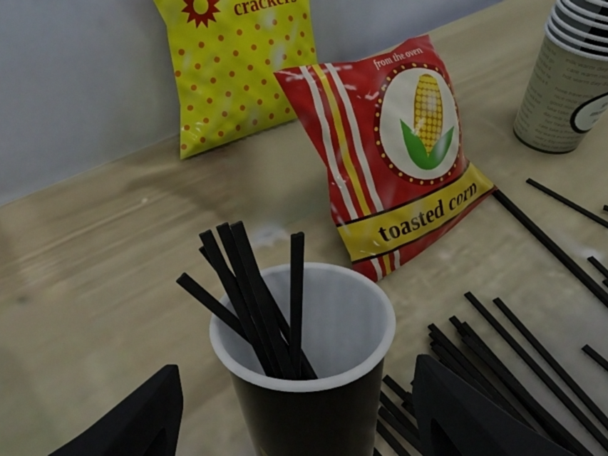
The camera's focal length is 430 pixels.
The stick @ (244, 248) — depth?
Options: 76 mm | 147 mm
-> 147 mm
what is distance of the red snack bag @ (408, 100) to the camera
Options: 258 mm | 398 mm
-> 258 mm
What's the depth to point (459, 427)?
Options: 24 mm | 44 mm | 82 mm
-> 82 mm
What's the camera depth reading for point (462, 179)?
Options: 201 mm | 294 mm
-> 294 mm
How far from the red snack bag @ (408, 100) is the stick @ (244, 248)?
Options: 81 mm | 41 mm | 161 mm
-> 161 mm
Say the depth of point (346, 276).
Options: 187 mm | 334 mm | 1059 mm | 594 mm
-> 187 mm
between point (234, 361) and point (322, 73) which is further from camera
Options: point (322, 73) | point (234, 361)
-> point (322, 73)
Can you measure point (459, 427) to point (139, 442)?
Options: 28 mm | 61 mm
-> 61 mm
